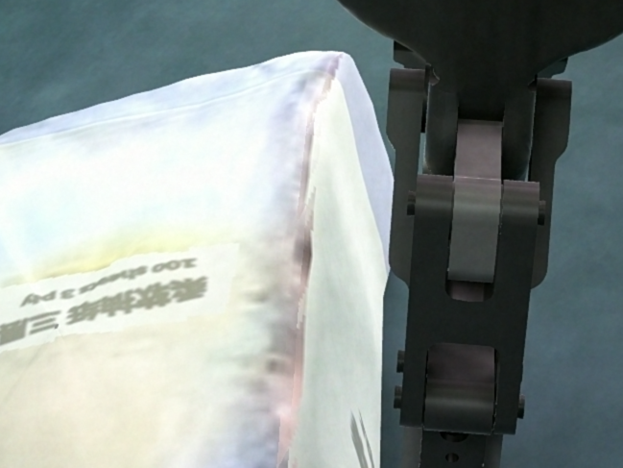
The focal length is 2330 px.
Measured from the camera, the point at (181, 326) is 55 cm away.
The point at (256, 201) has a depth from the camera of 58 cm.
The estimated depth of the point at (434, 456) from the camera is 51 cm.
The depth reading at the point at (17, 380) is 56 cm.
